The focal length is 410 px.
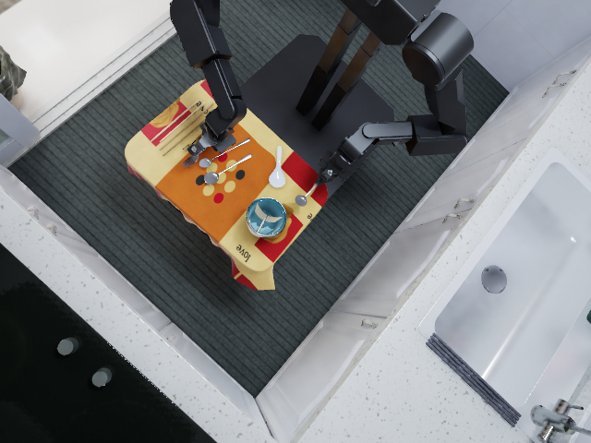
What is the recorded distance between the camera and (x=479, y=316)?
138.4 centimetres

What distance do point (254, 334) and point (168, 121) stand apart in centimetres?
98.6

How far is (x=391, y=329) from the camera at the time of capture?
1.11 metres

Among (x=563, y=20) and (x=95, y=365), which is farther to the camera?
(x=563, y=20)

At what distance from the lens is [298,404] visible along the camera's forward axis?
1.26 meters

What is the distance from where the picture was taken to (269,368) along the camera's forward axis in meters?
1.80

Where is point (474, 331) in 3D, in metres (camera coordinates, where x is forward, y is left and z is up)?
(1.370, -0.600, -0.371)

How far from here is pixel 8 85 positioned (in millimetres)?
1555

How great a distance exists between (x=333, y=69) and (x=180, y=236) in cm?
96.3

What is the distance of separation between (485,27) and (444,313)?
163.4 cm

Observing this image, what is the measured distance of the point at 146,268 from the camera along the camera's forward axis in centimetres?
176.0

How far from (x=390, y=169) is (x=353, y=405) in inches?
52.22

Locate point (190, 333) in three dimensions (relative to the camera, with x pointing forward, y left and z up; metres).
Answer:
(1.753, 0.454, -0.486)

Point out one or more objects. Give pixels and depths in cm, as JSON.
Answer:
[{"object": "teal container", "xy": [266, 208], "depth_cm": 133.3}, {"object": "white spoon", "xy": [277, 177], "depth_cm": 139.4}, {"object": "tablecloth", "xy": [225, 198], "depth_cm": 134.6}]

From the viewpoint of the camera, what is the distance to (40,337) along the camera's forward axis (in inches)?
36.15

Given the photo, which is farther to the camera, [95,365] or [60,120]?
[60,120]

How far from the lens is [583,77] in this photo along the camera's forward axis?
1.42 meters

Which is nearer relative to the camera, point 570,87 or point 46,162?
point 570,87
